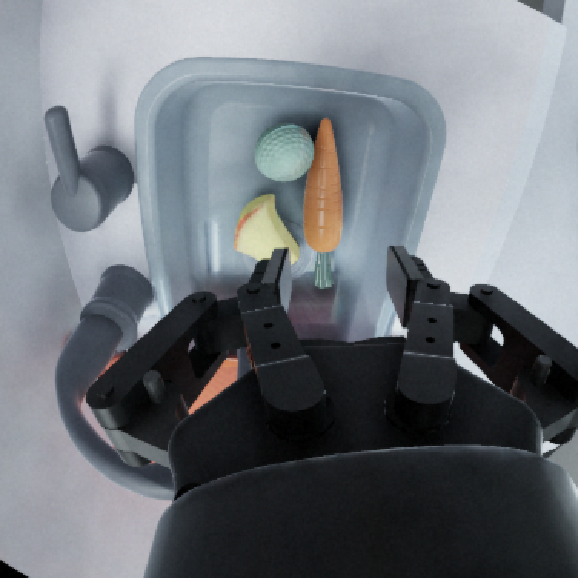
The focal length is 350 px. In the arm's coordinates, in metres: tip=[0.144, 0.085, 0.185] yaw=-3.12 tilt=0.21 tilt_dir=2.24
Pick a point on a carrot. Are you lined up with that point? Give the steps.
Carrot: pixel (323, 180)
Where the gripper would land: (315, 190)
Error right in the image ≈ 0.006 m
Error up in the image ≈ 0.007 m
Image right, in the arm's axes = (cos(yaw), sin(yaw)) = (cos(-3.12), sin(-3.12)) = (-1.000, -0.022)
Image up, in the arm's axes = (-sin(yaw), cos(yaw)) = (0.022, -1.000)
Move = error right × image right + error up × image up = 0.006 × (-1.000, -0.022) + 0.007 × (0.022, -1.000) = (-0.006, -0.007) m
Goal = tip + move = (0.144, 0.085) + (-0.006, -0.007) = (0.138, 0.078) m
Distance to move = √((-0.006)² + (-0.007)²) = 0.009 m
Lined up (within 0.02 m)? 0.009 < 0.02, so yes
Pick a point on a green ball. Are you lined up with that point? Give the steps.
Green ball: pixel (285, 149)
Where the gripper would land: (315, 190)
Error right in the image ≈ -0.020 m
Error up in the image ≈ 0.034 m
Image right, in the arm's axes = (cos(yaw), sin(yaw)) = (cos(-3.12), sin(-3.12)) = (-1.000, -0.022)
Image up, in the arm's axes = (-sin(yaw), cos(yaw)) = (0.022, -1.000)
Move = error right × image right + error up × image up = -0.020 × (-1.000, -0.022) + 0.034 × (0.022, -1.000) = (0.021, -0.034) m
Goal = tip + move = (0.144, 0.085) + (0.021, -0.034) = (0.165, 0.051) m
Distance to move = √(0.021² + (-0.034)²) = 0.040 m
Lined up (within 0.02 m)? 0.040 ≥ 0.02, so no
